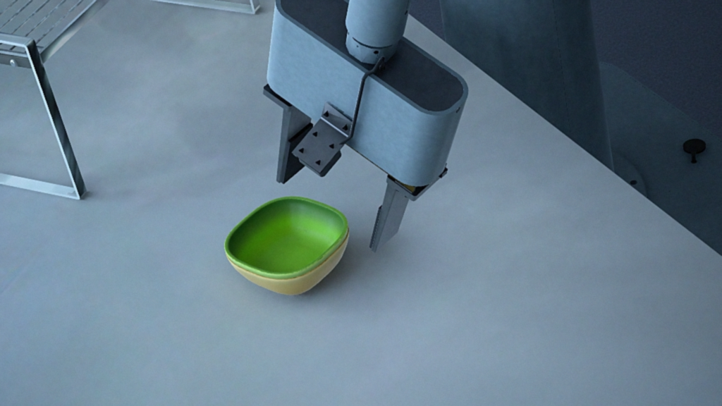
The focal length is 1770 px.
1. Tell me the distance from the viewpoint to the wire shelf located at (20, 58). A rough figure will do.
1.5 m or so.
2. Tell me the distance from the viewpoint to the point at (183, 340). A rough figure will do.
1.4 m or so.
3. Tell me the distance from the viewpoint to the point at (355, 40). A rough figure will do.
1.2 m or so.
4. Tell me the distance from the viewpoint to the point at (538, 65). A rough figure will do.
1.9 m or so.
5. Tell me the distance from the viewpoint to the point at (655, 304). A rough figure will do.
1.4 m or so.
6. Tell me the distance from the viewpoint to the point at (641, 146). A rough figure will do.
2.2 m or so.
